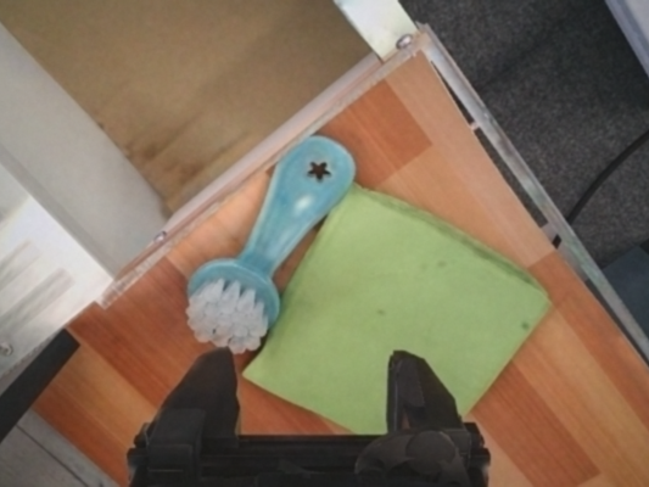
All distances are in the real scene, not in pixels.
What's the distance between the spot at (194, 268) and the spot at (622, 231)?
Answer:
69.8 cm.
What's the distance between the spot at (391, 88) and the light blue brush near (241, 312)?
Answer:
10.5 cm.
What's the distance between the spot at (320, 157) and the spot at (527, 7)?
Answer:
58.1 cm.
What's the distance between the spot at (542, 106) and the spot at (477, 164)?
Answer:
56.0 cm.
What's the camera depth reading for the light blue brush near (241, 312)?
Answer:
24.4 cm.
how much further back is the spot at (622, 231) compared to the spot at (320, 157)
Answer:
57.1 cm.
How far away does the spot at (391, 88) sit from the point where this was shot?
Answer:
23.6 cm.
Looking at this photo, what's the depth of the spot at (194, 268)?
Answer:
26.7 cm.
